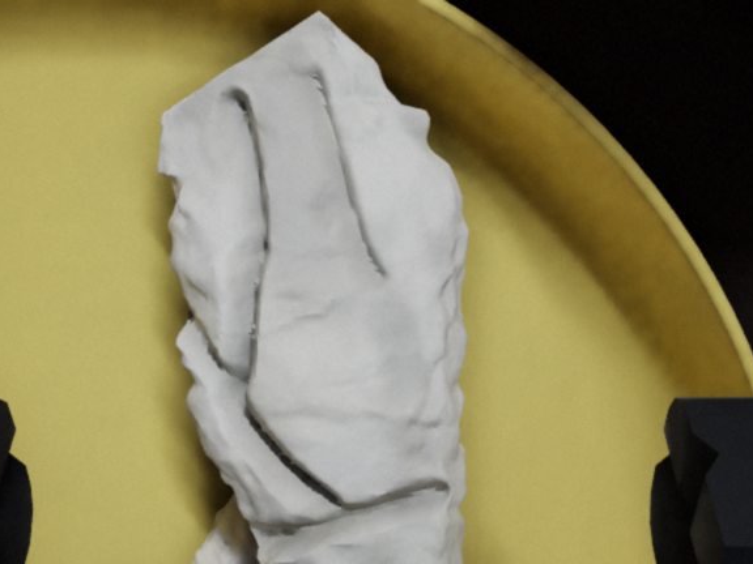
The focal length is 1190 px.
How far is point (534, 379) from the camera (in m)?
0.17
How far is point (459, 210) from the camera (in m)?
0.15
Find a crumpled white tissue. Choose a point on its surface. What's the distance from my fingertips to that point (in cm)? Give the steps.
Where the fingertips would meet: at (340, 437), depth ≈ 10.4 cm
Crumpled white tissue: at (366, 406), depth ≈ 13.7 cm
Ahead = object depth - fingertip depth = 13.7 - 10.4 = 3.3 cm
Right of the fingertips ≈ 0.2 cm
Down from the fingertips ≈ 0.1 cm
Distance = √(ahead² + right² + down²) = √(3.3² + 0.2² + 0.1²) = 3.3 cm
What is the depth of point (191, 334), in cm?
14.4
